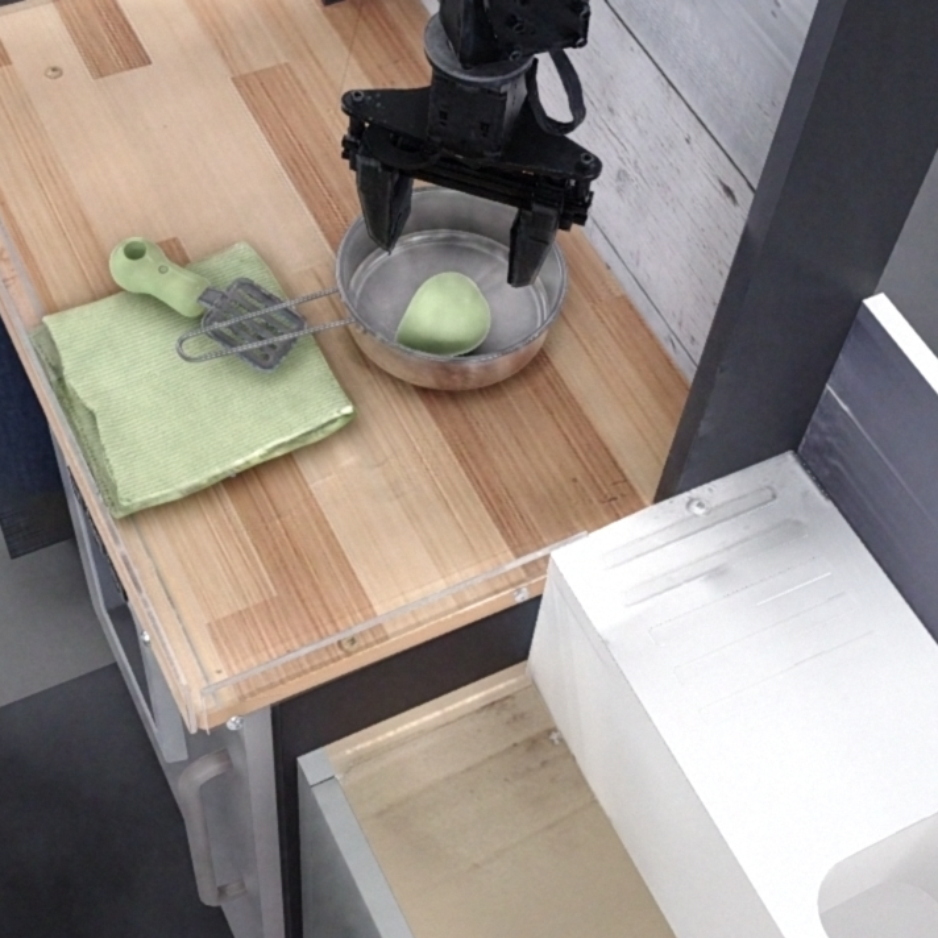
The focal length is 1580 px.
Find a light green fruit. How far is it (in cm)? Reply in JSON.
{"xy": [453, 312], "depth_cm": 65.0}
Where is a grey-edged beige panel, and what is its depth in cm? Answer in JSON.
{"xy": [339, 903], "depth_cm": 68.9}
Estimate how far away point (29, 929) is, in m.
1.059
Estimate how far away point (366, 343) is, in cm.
66.4
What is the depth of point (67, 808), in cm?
110.7
